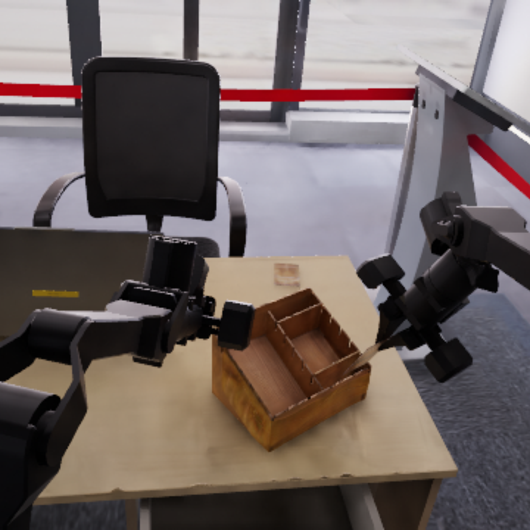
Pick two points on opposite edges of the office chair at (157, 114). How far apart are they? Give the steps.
Actual size ≈ 50.4 cm
Opposite edges: (142, 214), (166, 58)
Size in the image = √((166 − 142)² + (214 − 58)²) = 158 px
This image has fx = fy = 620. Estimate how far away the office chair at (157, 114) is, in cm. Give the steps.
Distance = focal length × actual size ÷ size in the image = 620 × 50.4 ÷ 158 = 197.8 cm
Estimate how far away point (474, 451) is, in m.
1.906
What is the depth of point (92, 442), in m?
0.892
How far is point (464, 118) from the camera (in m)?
1.800
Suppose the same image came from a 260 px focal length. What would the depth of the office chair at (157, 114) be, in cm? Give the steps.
Distance = focal length × actual size ÷ size in the image = 260 × 50.4 ÷ 158 = 82.9 cm
